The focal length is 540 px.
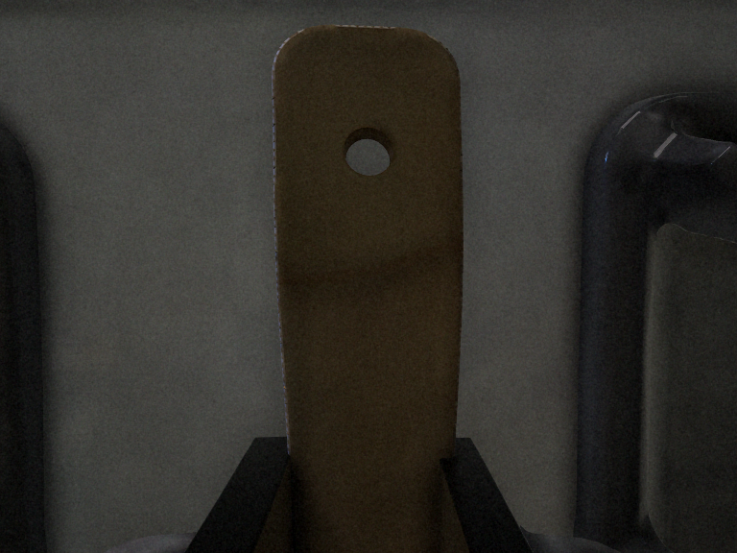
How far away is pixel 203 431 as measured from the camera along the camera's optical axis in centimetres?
14.0

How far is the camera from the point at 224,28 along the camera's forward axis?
0.444 ft

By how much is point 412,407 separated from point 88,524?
4.31 inches

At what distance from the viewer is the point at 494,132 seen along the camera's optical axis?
0.450 ft

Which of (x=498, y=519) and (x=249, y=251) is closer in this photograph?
(x=498, y=519)

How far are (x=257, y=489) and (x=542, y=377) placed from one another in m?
0.092

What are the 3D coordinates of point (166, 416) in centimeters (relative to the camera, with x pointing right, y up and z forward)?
(-5.2, -3.6, 14.0)

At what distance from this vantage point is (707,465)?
171 millimetres

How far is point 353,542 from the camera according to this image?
0.269 ft

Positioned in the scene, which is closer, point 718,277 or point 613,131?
point 613,131

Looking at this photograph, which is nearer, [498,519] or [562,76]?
[498,519]

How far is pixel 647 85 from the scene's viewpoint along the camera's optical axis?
0.137 m

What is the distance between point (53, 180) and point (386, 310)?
10.5 centimetres

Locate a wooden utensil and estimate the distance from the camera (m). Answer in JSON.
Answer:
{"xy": [337, 87], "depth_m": 0.077}

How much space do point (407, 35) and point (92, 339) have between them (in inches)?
4.37

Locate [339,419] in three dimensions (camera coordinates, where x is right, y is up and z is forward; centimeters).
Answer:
(-0.4, -2.1, 8.1)

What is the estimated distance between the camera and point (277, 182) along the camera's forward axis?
0.257 feet

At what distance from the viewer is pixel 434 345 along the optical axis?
0.080 m
